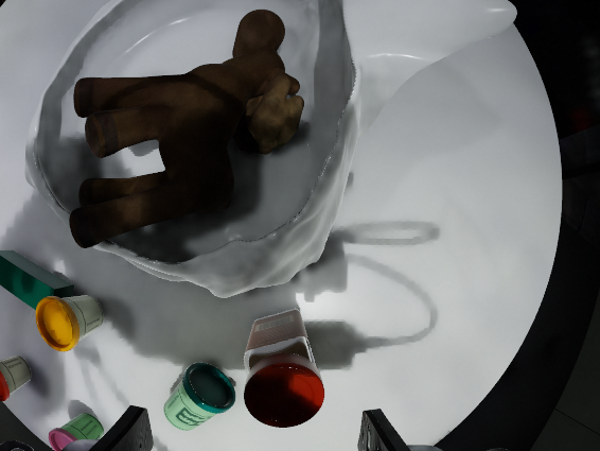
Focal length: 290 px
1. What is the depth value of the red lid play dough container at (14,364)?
Approximately 196 millimeters.
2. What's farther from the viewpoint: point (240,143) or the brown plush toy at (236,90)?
Point (240,143).
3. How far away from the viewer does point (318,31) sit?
Approximately 200 millimeters.
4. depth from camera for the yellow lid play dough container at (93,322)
Approximately 211 millimeters.
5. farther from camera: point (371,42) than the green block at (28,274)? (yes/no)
No.
